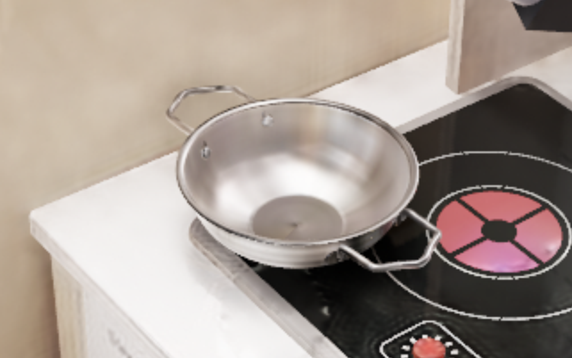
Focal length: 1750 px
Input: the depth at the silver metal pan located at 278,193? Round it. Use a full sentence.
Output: Looking through the camera, the silver metal pan located at 278,193 is about 0.73 m away.
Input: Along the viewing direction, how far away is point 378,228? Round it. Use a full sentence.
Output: Relative to the camera, point 378,228 sits at a depth of 0.67 m.
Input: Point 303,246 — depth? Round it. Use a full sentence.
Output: In camera coordinates, point 303,246 has a depth of 0.66 m.
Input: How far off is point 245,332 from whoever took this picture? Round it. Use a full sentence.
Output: In this image, the depth of point 245,332 is roughly 0.67 m.
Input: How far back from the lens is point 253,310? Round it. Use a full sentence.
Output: In this image, the depth of point 253,310 is roughly 0.68 m.
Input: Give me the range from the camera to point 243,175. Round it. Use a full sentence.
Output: The depth at point 243,175 is 0.73 m.
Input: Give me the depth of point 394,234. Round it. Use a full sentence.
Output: Judging by eye, point 394,234 is 0.71 m from the camera.
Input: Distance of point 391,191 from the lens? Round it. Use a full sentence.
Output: Point 391,191 is at a depth of 0.71 m.
